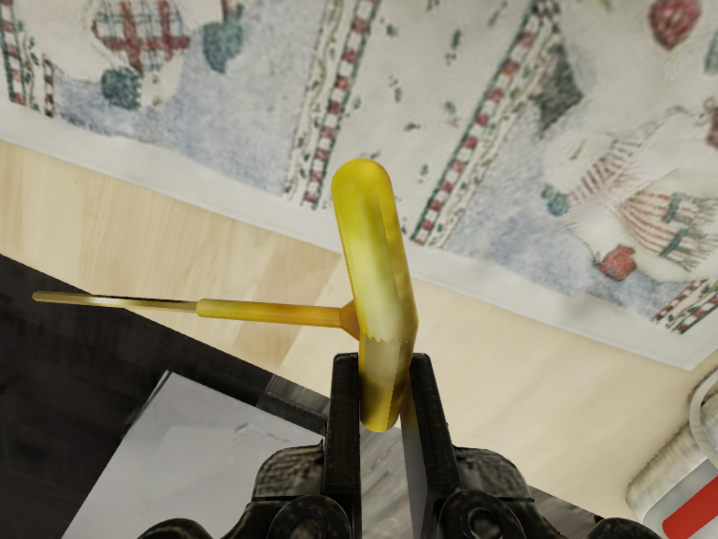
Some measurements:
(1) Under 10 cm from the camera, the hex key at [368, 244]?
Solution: Yes
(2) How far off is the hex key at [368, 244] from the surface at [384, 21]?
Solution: 16.0 cm
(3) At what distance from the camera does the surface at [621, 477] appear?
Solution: 33.0 cm
